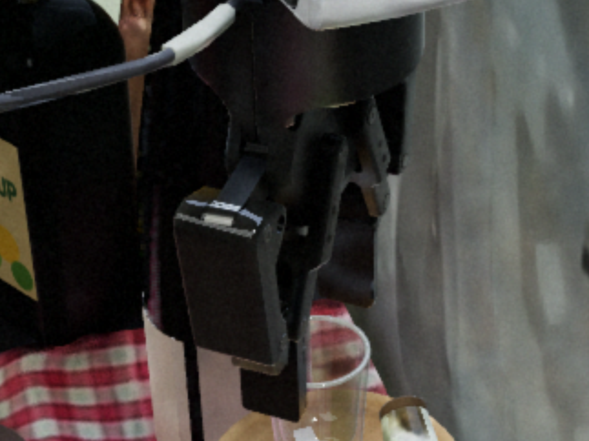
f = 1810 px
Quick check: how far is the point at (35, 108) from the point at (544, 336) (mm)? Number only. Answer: 281
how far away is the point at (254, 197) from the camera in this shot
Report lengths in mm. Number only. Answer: 545
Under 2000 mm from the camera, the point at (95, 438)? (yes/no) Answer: Yes
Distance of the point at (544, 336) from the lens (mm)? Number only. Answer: 645
